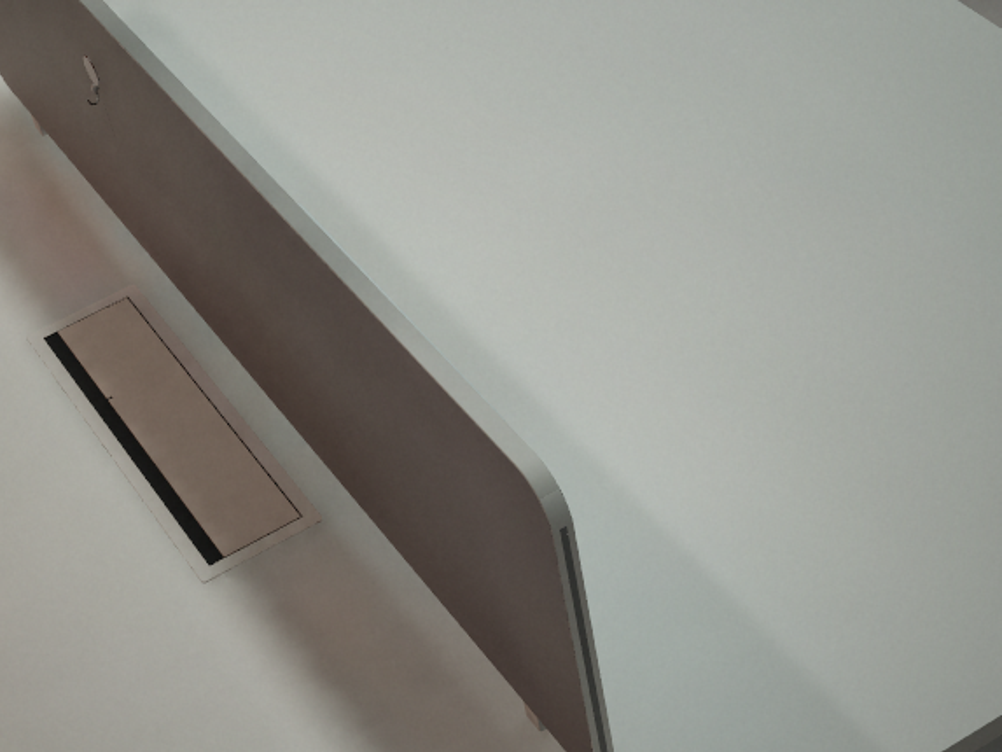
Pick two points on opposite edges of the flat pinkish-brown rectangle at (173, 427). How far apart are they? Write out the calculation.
Actual size: about 7.7 cm
Opposite edges: (145, 449), (209, 401)
Size in the image = sqrt((209 - 145)^2 + (449 - 401)^2) = 80 px
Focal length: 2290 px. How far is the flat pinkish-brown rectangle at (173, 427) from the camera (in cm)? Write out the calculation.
Distance = focal length * actual size / size in the image = 2290 * 7.7 / 80 = 220.4 cm
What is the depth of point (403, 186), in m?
2.277
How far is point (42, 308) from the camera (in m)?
2.230
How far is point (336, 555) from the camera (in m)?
1.934
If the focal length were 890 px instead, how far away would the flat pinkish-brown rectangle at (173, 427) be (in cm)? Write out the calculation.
Distance = focal length * actual size / size in the image = 890 * 7.7 / 80 = 85.7 cm
